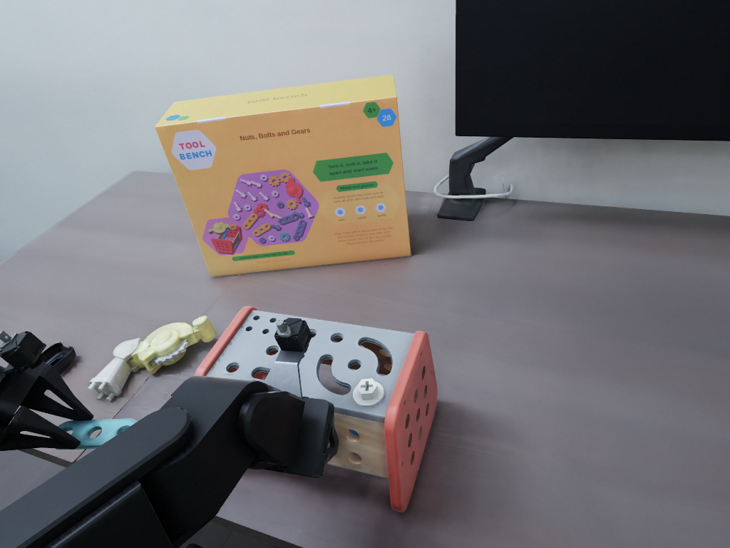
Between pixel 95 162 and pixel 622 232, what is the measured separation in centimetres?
143.8

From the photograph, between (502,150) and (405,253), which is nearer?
(405,253)

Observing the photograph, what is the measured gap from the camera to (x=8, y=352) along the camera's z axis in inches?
20.28

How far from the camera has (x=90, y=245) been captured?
1.20 m

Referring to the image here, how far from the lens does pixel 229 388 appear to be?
40.6 centimetres

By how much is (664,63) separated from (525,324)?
0.42 meters

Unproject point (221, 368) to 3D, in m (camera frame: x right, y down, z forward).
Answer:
(-0.166, 0.109, 0.623)

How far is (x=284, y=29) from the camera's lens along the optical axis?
1.11 metres

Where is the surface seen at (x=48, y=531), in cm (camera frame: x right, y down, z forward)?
(-17.7, 14.3, 30.0)

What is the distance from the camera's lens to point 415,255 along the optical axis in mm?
1007

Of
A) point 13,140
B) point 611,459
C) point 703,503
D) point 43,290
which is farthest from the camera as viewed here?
point 13,140

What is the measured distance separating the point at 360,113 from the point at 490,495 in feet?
1.87

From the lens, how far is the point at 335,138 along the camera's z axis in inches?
34.02

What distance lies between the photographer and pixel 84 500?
0.31 m

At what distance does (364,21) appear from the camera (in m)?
1.04

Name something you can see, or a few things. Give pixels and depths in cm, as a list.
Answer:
- yellow toy saw (165, 342): 83.4 cm
- yellow cardboard toy box (343, 194): 92.7 cm
- white hex head bolt (367, 392): 54.9 cm

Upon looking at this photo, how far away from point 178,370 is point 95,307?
28.3 centimetres

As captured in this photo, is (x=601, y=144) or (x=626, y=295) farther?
(x=601, y=144)
